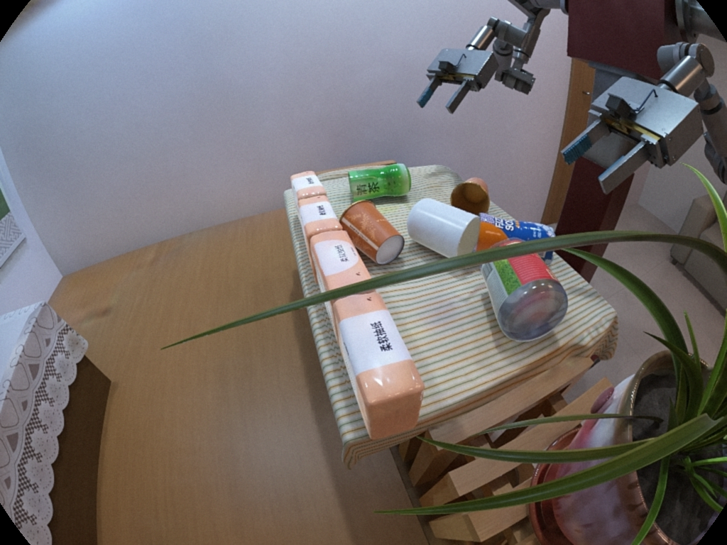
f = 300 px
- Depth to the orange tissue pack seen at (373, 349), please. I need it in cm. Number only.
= 22.7
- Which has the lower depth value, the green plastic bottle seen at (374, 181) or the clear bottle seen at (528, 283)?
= clear bottle
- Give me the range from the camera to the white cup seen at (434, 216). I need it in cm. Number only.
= 41.4
